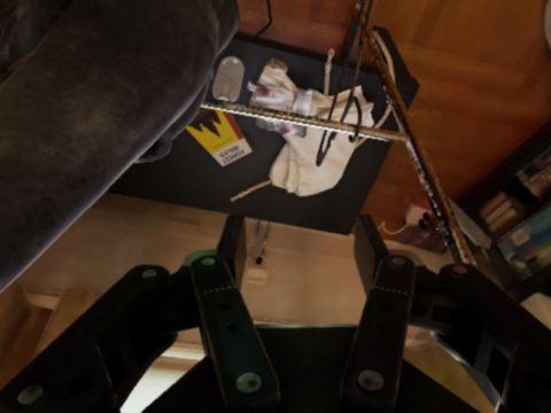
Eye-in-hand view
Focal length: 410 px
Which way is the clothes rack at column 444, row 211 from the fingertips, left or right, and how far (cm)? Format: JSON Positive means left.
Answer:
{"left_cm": -19.4}
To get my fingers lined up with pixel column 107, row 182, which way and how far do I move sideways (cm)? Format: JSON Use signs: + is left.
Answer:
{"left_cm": 12.3}
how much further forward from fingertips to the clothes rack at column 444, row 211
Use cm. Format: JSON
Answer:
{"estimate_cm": 32.0}
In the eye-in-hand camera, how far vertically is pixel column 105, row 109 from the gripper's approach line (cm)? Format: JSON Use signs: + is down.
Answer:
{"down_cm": -3.1}
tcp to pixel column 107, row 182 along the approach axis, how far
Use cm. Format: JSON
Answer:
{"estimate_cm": 8.2}
